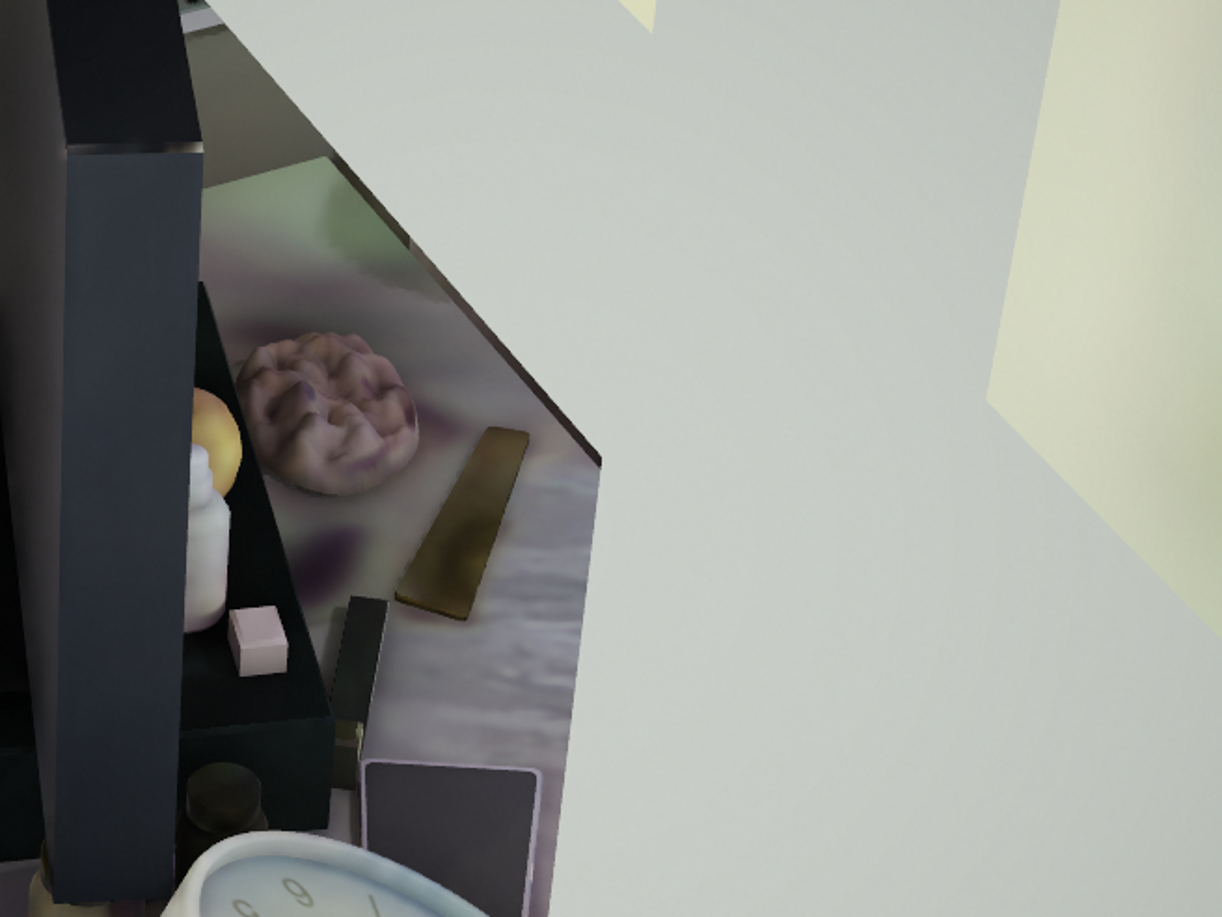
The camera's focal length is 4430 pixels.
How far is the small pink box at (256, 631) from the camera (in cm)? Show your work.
Actual size: about 4.0 cm
Edges: (254, 607), (261, 674)
Size in pixels = sqrt((261 - 254)^2 + (674 - 607)^2) = 67 px
Depth = focal length * actual size / size in pixels = 4430 * 4.0 / 67 = 264.5 cm
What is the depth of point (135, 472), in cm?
218.7
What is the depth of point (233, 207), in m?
3.133
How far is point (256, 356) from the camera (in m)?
2.951
